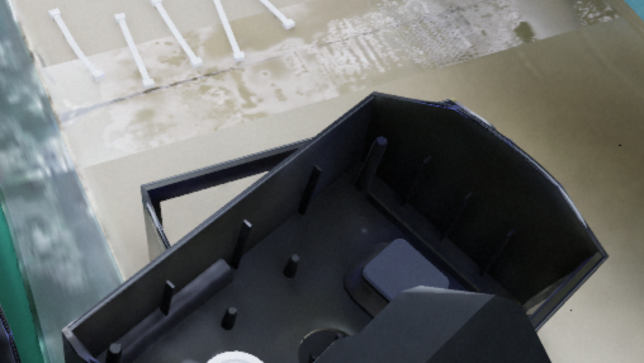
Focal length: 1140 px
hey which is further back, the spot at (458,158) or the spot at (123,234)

spot at (123,234)

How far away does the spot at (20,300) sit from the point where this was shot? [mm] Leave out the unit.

637

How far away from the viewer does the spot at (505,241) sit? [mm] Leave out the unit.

513

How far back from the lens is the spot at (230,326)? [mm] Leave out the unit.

492

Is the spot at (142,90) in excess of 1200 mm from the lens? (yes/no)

no

